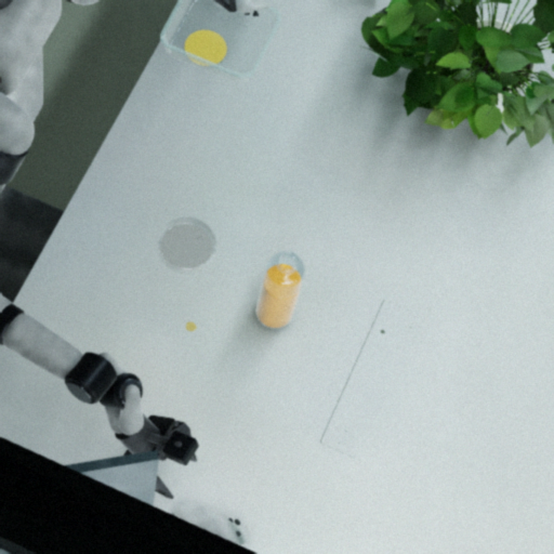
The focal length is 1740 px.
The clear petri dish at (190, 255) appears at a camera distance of 3.05 m.
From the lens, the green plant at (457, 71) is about 3.04 m away.
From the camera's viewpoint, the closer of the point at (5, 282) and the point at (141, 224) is the point at (141, 224).
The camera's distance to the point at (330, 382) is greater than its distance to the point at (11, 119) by 0.43 m.
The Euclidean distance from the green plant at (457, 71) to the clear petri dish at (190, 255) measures 0.57 m.
